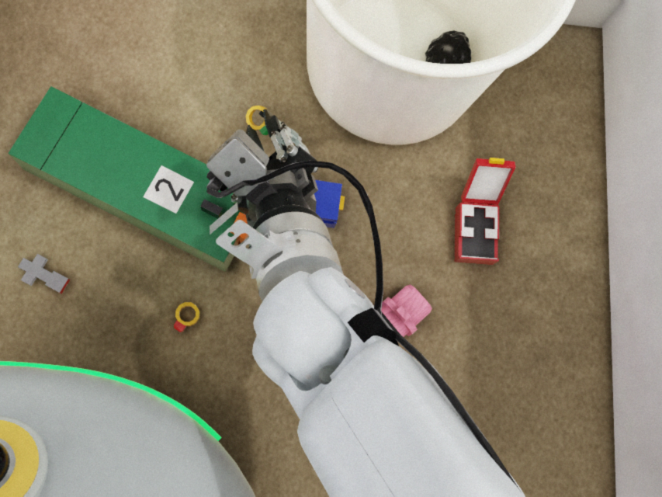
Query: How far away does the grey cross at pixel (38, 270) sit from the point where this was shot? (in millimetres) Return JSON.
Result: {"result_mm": 824}
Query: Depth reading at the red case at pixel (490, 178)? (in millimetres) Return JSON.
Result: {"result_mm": 847}
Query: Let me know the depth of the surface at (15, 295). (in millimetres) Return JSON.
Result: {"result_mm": 823}
